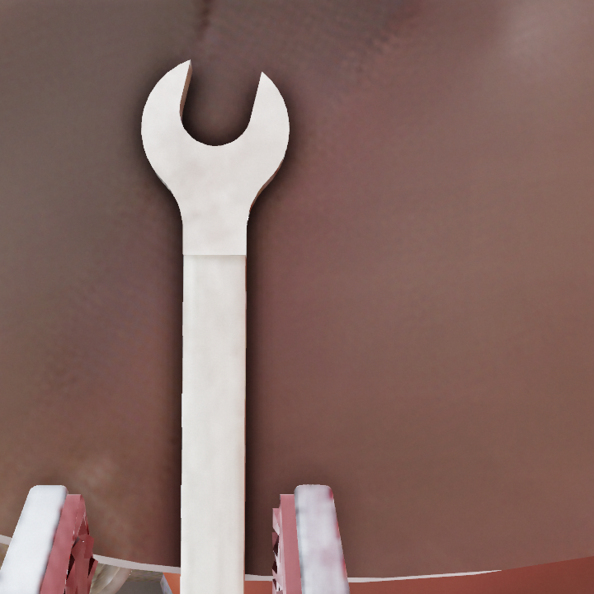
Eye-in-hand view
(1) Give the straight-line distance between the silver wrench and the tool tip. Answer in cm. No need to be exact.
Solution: 3
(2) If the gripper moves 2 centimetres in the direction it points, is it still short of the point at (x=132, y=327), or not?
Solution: Yes
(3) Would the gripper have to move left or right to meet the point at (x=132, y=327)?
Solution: left
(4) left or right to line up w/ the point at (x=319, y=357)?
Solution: right
